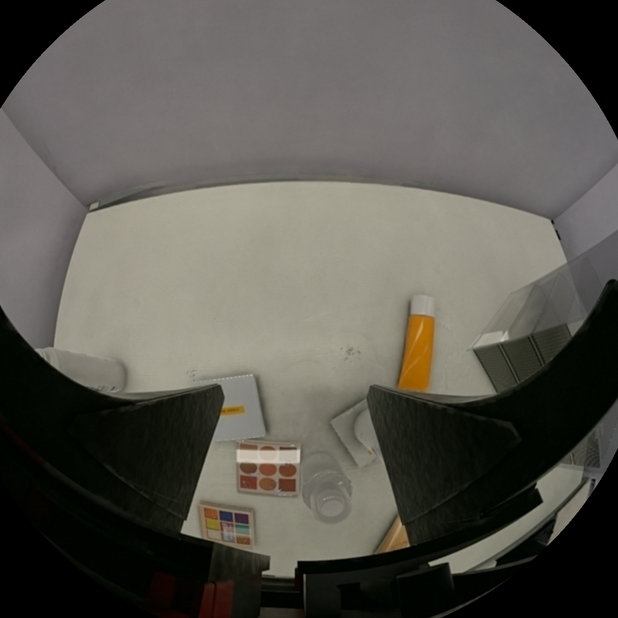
In camera coordinates, the eyeshadow palette at pixel (265, 465) has a depth of 228 mm.
The distance separating the spot at pixel (376, 158) and the eyeshadow palette at pixel (265, 465) is roughly 449 mm.
Measured from the camera, the translucent grey bottle at pixel (325, 468) is 189 mm away.
Relative to the camera, the orange tube at pixel (417, 380) sits at a depth of 266 mm.
Of the spot at pixel (279, 129) and the spot at pixel (89, 355), the one sitting further away is the spot at pixel (279, 129).
Comparing how far the spot at pixel (376, 158) and the spot at pixel (419, 393) are from the camera, the farther is the spot at pixel (376, 158).
Taking depth into account, the orange tube at pixel (417, 380) and the translucent grey bottle at pixel (325, 468) are 149 mm apart.
